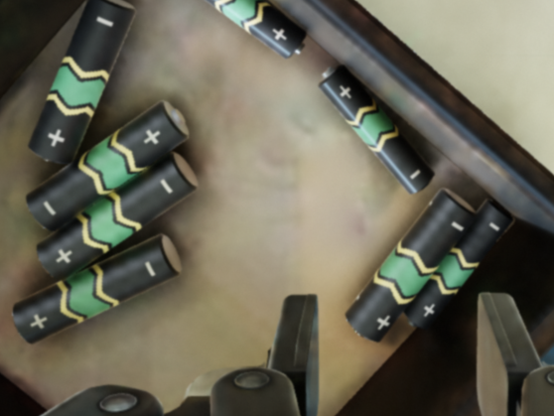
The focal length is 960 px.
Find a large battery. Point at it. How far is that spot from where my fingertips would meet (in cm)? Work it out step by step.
Where the fingertips would meet: pixel (399, 342), depth ≈ 18.5 cm
Large battery: pixel (132, 279), depth ≈ 27.1 cm
Ahead = object depth - fingertip depth = 27.1 - 18.5 = 8.6 cm
Right of the fingertips ≈ -7.2 cm
Down from the fingertips ≈ 0.6 cm
Straight-line distance = √(ahead² + right² + down²) = √(8.6² + (-7.2)² + 0.6²) = 11.2 cm
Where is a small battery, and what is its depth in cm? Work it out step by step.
Location: (405, 165)
Opposite edges: (325, 69), (425, 187)
Apparent size = √((425 - 325)² + (187 - 69)²) = 155 px
True size ≈ 4.4 cm
Distance = focal length · true size / apparent size = 960 · 4.4 / 155 = 27.3 cm
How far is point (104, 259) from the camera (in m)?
0.28
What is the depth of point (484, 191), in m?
0.28
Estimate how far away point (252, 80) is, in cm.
27.7
